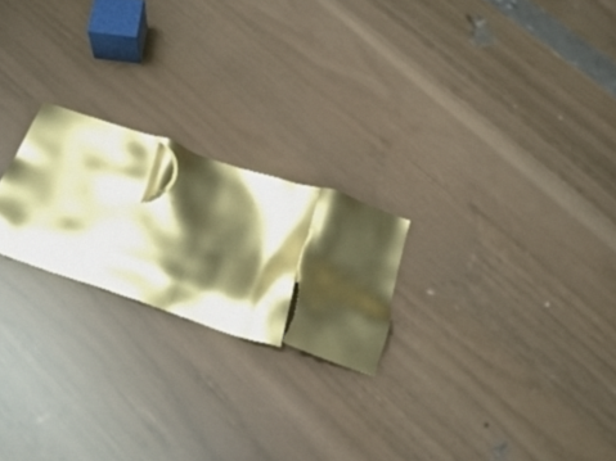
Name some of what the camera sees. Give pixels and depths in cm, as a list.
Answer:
- crinkled gold strip [179, 256]: 35.0 cm
- crinkled gold sheet [124, 170]: 36.4 cm
- blue block [109, 14]: 37.0 cm

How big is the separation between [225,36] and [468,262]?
176 millimetres

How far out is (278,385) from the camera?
343mm

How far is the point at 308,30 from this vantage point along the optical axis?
41.2 centimetres

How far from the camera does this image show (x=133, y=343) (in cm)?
34.1

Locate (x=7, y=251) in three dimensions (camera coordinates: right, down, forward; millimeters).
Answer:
(-140, 10, 344)

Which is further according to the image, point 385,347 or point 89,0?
point 89,0

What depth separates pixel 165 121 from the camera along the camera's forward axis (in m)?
0.381

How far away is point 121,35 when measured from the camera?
0.367m

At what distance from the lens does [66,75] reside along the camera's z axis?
1.256 feet

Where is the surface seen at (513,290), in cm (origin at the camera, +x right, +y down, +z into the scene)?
(10.0, 2.9, 37.4)

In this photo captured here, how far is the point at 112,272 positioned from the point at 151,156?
0.206ft

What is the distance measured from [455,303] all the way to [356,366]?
0.059 meters

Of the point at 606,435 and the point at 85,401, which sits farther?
the point at 606,435

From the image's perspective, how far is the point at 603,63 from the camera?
1.407 feet

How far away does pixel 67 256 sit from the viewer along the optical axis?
1.136 ft

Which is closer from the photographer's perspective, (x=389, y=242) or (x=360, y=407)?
(x=360, y=407)

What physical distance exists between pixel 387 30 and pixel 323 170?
0.315ft
